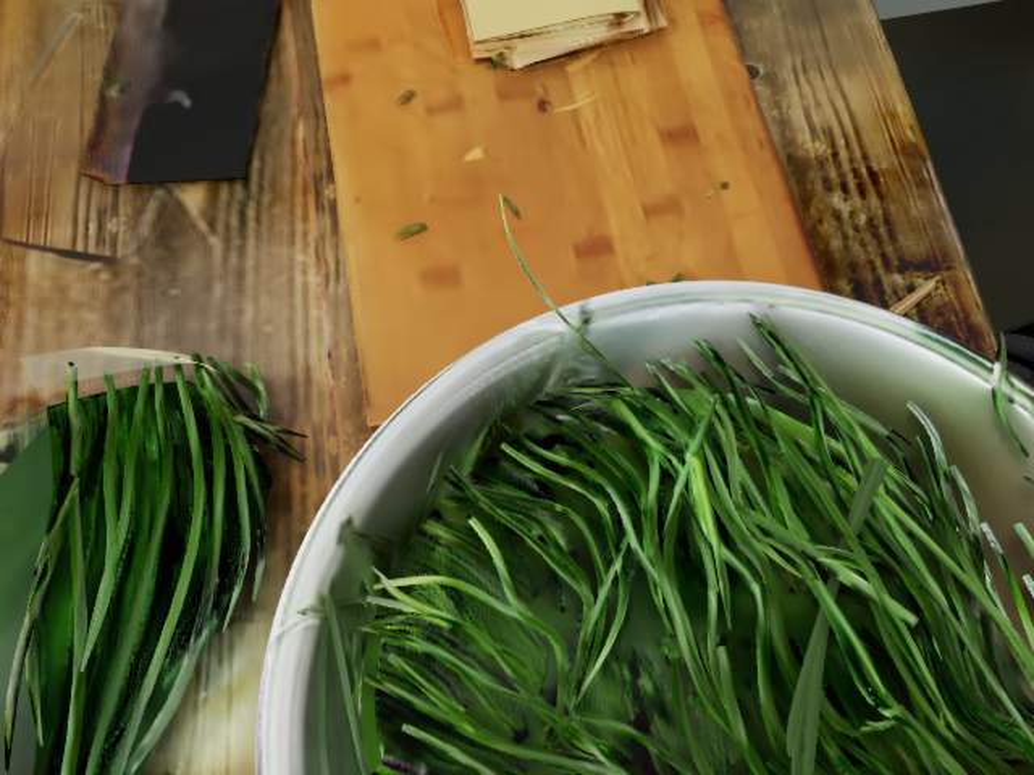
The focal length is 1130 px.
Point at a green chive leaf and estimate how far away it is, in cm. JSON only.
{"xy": [853, 583], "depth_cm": 48.6}
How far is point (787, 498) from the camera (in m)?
0.511
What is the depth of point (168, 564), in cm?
54.6
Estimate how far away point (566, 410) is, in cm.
53.7
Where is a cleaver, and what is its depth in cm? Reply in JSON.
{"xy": [146, 113], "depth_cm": 72.8}
